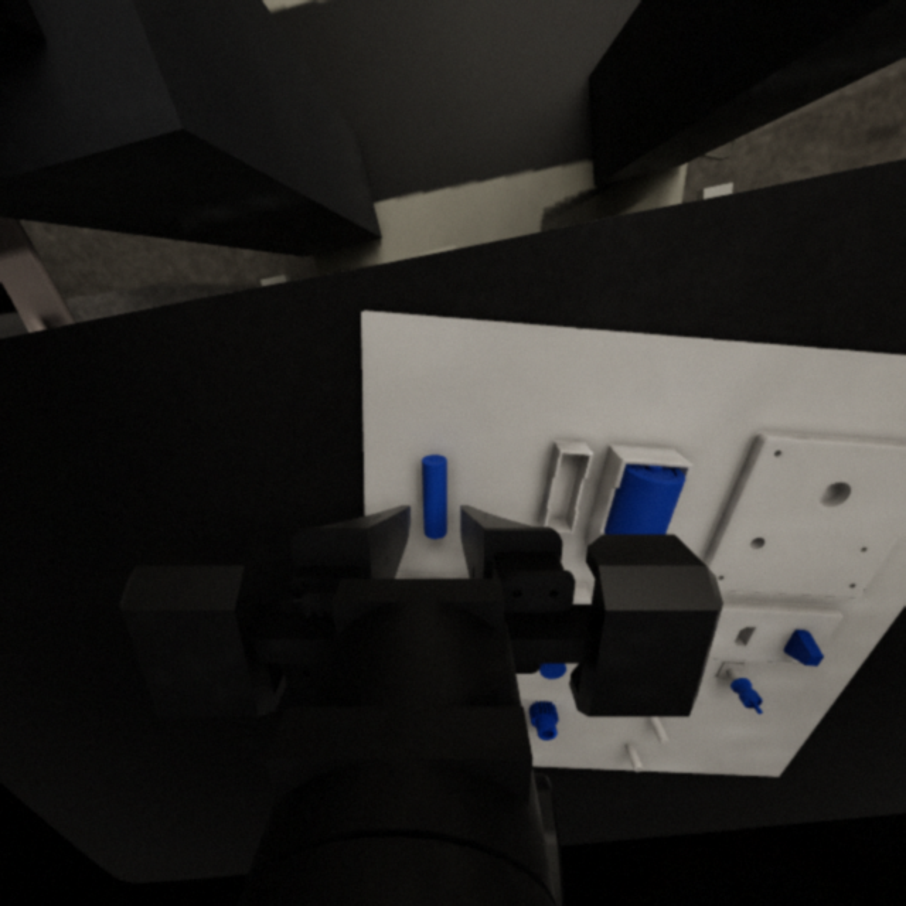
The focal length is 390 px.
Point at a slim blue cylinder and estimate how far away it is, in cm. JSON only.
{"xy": [429, 465], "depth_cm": 21.6}
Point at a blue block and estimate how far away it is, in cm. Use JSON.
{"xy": [803, 639], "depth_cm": 27.2}
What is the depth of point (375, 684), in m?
0.085
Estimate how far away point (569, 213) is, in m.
0.658
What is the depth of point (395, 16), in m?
0.558
